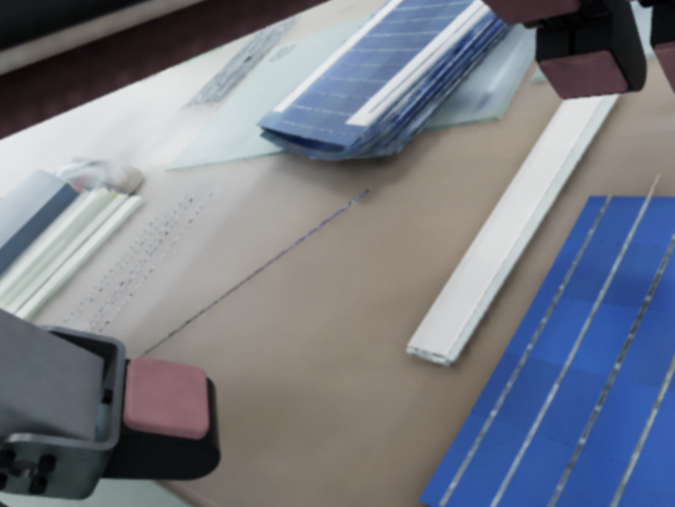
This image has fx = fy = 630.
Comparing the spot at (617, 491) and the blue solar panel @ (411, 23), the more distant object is the blue solar panel @ (411, 23).
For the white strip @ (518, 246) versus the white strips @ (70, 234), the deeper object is the white strips.
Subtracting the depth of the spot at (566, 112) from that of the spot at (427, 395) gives -0.077 meters.
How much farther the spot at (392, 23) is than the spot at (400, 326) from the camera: 0.206 meters.
